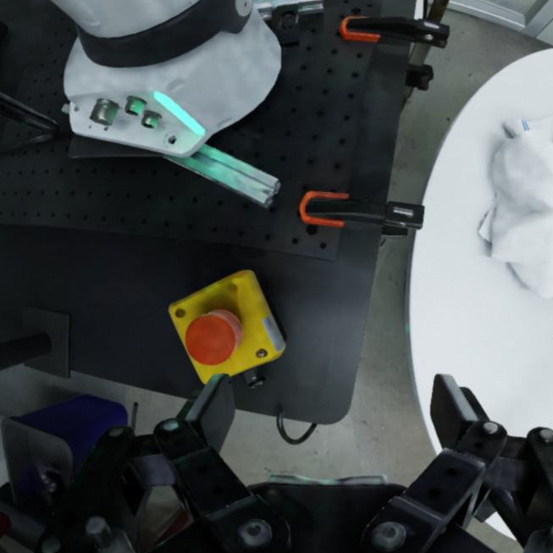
(1) how far apart the white cloth at (531, 212) and point (67, 527)
Solution: approximately 17.4 inches
(2) How far from point (387, 250) is the emergency stop button at (216, 328)?
Solution: approximately 36.8 inches
(3) Depth reading at point (58, 80)?
Solution: approximately 14.8 inches
(4) Find the depth of point (387, 250).
Solution: approximately 43.1 inches
(5) Would you say the emergency stop button at (216, 328) lies more than 4.6 inches from where the camera is? Write 1 for yes and 0 for no.
Solution: 1
